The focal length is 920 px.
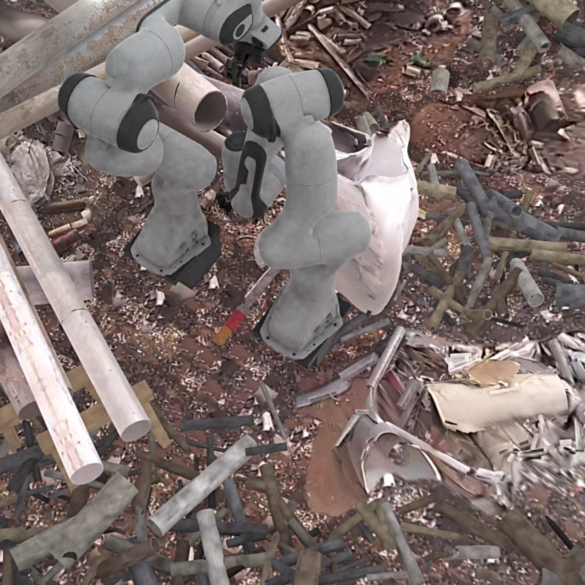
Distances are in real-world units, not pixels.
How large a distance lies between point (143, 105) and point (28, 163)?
976 mm

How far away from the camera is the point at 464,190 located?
2.705m

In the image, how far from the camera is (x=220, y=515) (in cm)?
221.6

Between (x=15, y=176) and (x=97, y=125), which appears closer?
(x=97, y=125)

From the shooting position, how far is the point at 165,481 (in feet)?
7.464

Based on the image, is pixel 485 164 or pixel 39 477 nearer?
pixel 39 477

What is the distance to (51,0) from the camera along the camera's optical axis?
2.558 meters

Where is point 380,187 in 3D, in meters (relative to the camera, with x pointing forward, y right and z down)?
(2.130, 0.204, -0.244)

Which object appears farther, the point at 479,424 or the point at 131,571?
the point at 479,424

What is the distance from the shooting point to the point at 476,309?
243.7cm

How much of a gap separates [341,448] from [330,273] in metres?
0.450

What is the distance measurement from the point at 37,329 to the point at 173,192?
458 millimetres

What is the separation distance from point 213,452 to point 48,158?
1040 millimetres

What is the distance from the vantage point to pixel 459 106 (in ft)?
9.357

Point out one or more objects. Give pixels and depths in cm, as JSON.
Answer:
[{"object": "light grey cracked pole", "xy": [87, 344], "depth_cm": 215.7}, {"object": "cream half pipe", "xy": [464, 396], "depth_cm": 229.5}, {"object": "long curved beam", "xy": [65, 30], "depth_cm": 208.7}, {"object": "long pinkish-white pole", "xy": [40, 358], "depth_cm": 209.5}]

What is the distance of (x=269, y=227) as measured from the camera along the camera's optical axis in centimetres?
202.5

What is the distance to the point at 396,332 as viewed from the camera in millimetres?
2424

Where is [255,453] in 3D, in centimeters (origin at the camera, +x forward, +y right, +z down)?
(231.2, -9.4, 40.7)
